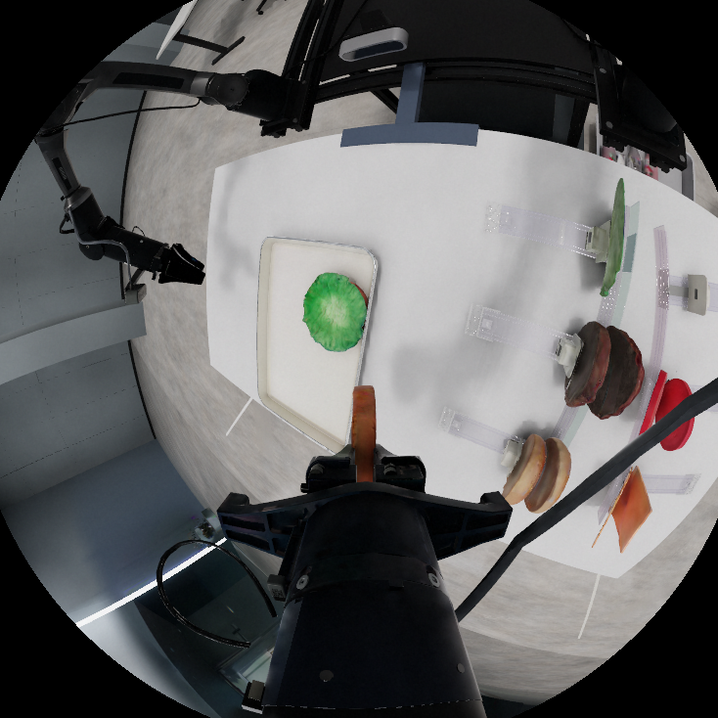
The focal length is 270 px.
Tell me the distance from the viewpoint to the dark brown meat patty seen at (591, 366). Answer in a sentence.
The camera sees the dark brown meat patty seen at (591, 366) at a depth of 17.3 centimetres.
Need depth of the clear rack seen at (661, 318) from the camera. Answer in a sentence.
The clear rack seen at (661, 318) appears at a camera distance of 15.4 centimetres.
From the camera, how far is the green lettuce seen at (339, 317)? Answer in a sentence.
From the viewpoint of this photo, the green lettuce seen at (339, 317) is 39.2 centimetres away.
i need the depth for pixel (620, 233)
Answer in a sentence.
In this image, the depth of pixel (620, 233) is roughly 12.0 centimetres.
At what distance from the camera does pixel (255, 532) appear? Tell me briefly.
Pixel (255, 532) is at a depth of 10.5 centimetres.
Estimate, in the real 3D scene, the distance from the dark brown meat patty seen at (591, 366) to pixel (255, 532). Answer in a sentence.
Pixel (255, 532) lies at a distance from the dark brown meat patty seen at (591, 366) of about 27.0 centimetres.
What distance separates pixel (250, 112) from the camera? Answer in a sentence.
Relative to the camera, pixel (250, 112) sits at a depth of 31.1 centimetres.
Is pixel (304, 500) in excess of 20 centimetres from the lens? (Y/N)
N
